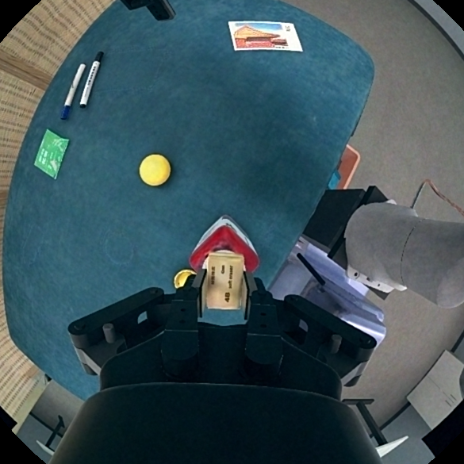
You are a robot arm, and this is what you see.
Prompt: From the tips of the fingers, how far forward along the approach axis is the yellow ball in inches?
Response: 6.4 inches.

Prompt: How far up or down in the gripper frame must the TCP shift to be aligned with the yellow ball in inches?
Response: 3.9 inches up.

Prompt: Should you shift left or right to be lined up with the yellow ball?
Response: Left.

